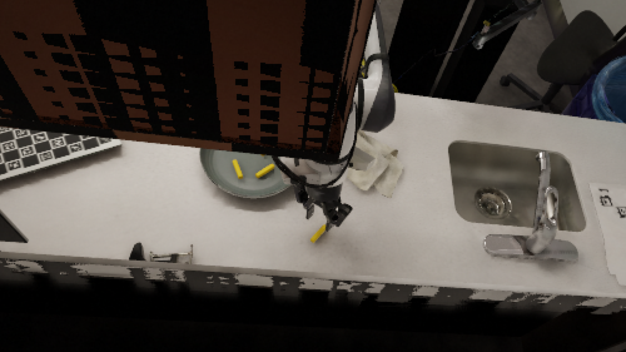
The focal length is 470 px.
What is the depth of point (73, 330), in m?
1.678
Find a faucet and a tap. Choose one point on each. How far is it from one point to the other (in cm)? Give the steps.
Faucet: at (507, 241), depth ~ 116.3 cm
Tap: at (543, 169), depth ~ 114.3 cm
Offset in the image plane ~ 19.4 cm
Depth offset = 116.3 - 114.3 = 2.0 cm
Straight-line distance = sqrt(offset in the image plane**2 + depth offset**2) = sqrt(19.4**2 + 2.0**2) = 19.5 cm
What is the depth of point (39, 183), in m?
1.026
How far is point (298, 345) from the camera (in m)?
1.801
